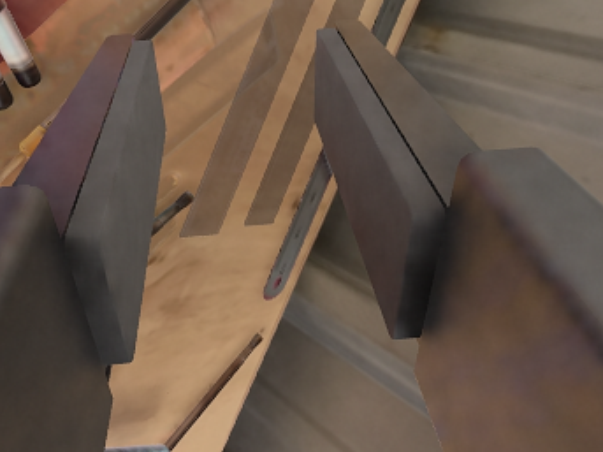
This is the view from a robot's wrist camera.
Prompt: Of pixel (123, 48) and pixel (4, 410), which lies nearer to the camera?
A: pixel (123, 48) B: pixel (4, 410)
Response: B

Prompt: Of pixel (115, 305) and pixel (355, 37), which lies nearer to the camera?
A: pixel (115, 305) B: pixel (355, 37)
Response: A

Prompt: Of pixel (18, 55) and pixel (387, 234), which lies nearer to the camera?
A: pixel (387, 234) B: pixel (18, 55)
Response: A

